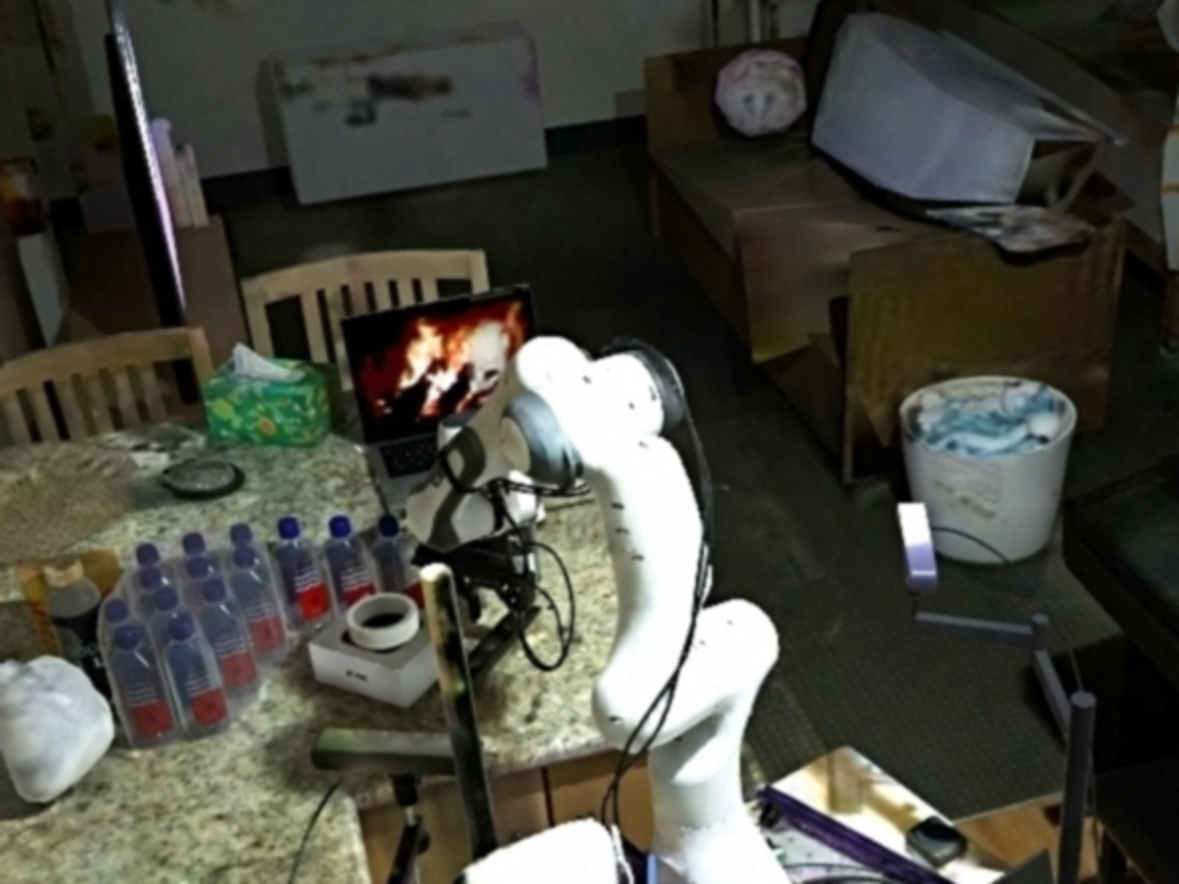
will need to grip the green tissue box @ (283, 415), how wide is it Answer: 0.15 metres
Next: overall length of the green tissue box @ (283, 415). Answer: 0.23 metres
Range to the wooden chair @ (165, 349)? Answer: 2.96 metres
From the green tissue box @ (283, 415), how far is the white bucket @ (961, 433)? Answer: 1.81 metres
